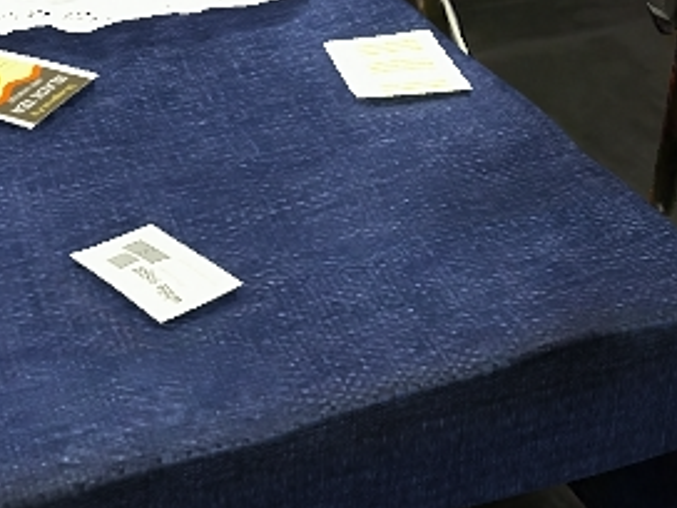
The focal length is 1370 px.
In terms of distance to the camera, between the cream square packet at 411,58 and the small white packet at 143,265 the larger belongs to the cream square packet.
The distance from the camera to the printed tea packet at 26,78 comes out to 25 inches.
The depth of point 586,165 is 24 inches.
